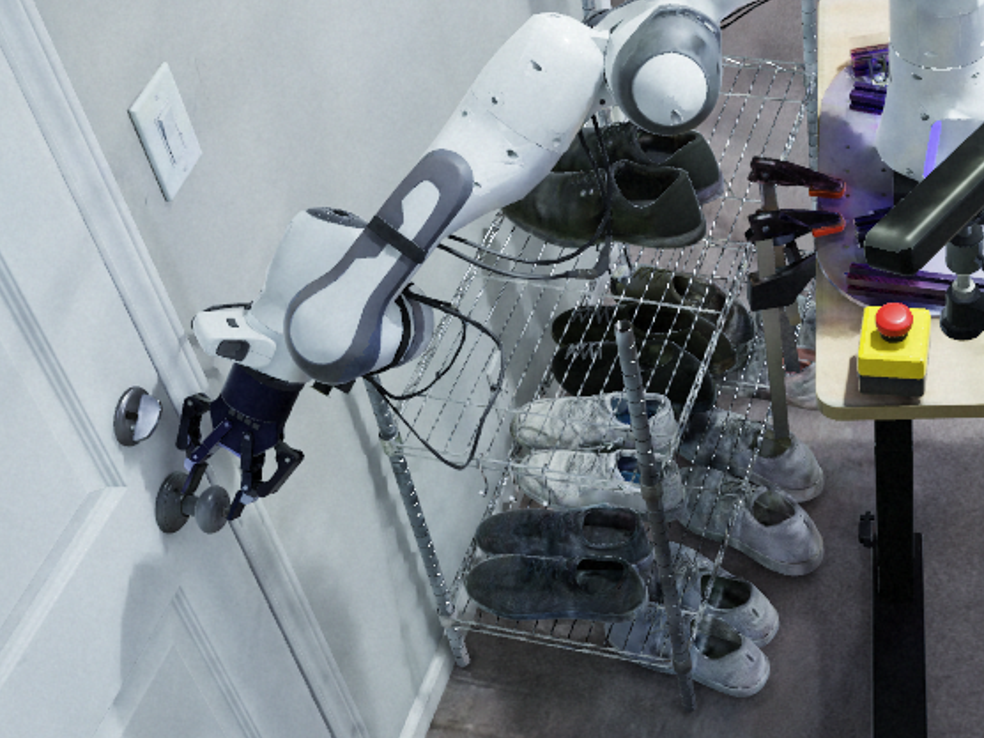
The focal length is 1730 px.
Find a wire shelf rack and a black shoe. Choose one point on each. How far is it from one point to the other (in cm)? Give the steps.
Wire shelf rack: pixel (630, 358), depth ≈ 211.7 cm
Black shoe: pixel (666, 204), depth ≈ 255.1 cm
Offset in the image plane ≈ 24.4 cm
Depth offset = 255.1 - 211.7 = 43.4 cm
Total distance = sqrt(offset in the image plane^2 + depth offset^2) = sqrt(24.4^2 + 43.4^2) = 49.8 cm
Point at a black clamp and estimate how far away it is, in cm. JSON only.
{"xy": [767, 287], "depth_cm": 192.5}
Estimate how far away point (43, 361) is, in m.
1.644
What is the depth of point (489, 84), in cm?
165.1
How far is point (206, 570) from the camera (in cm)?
198.4
